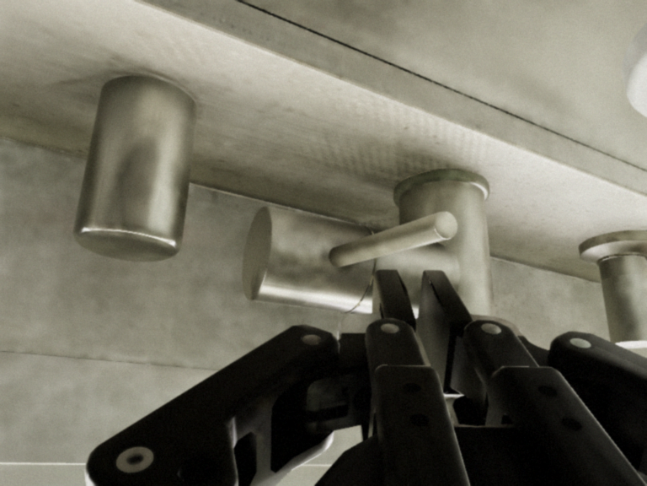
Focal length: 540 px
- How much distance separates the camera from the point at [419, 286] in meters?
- 0.257 meters
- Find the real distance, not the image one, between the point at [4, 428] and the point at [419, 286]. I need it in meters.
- 0.196 meters
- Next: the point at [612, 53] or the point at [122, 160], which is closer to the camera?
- The point at [122, 160]
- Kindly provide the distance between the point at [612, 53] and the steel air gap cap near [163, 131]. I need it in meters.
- 0.278 meters
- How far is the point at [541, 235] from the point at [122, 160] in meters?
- 0.283 meters
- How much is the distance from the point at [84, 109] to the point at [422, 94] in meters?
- 0.152 meters
